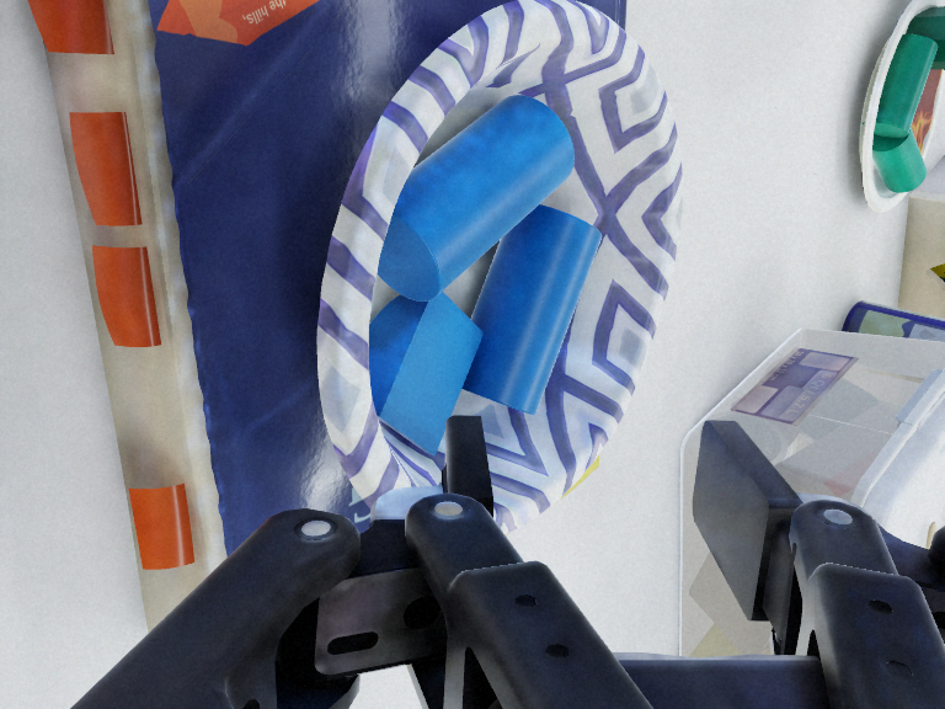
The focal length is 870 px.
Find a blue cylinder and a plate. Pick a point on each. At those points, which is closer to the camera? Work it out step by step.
Blue cylinder: at (481, 193), depth ≈ 22.1 cm
Plate: at (874, 198), depth ≈ 61.0 cm
Compare the depths: 22.1 < 61.0
Closer to the camera: blue cylinder
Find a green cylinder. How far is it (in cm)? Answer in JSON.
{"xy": [903, 169], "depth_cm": 61.0}
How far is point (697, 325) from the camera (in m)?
0.500
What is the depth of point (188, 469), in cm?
22.3
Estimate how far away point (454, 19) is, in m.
0.240
